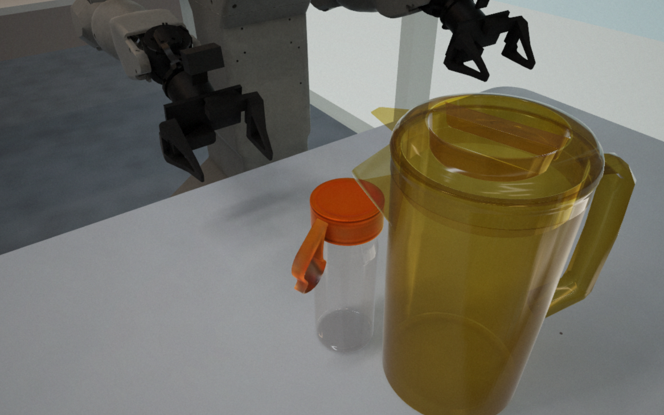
- How much distance separates the camera from the yellow water jug at pixel (443, 342)? Report lengths in centimeters. Just the number.
= 40.1
- distance from camera to the yellow jug lid at pixel (462, 140)? Report lengths in centimeters. Just the number.
= 37.0
- distance the orange cup lid at pixel (332, 208) and the yellow water jug at pixel (443, 342)
Report lengths in centimeters. Just the number.
= 14.6
